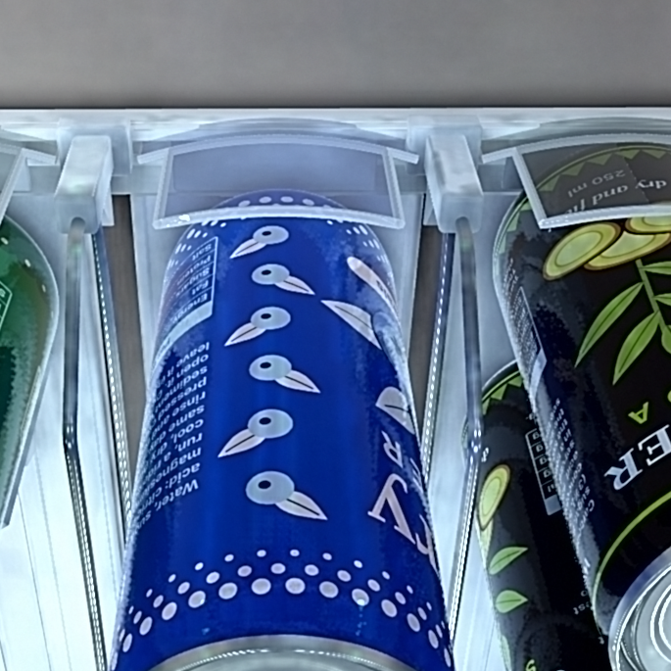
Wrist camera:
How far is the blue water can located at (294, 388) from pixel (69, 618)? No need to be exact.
17 centimetres
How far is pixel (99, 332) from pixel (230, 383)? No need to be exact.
9 centimetres
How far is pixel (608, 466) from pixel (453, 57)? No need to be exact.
11 centimetres
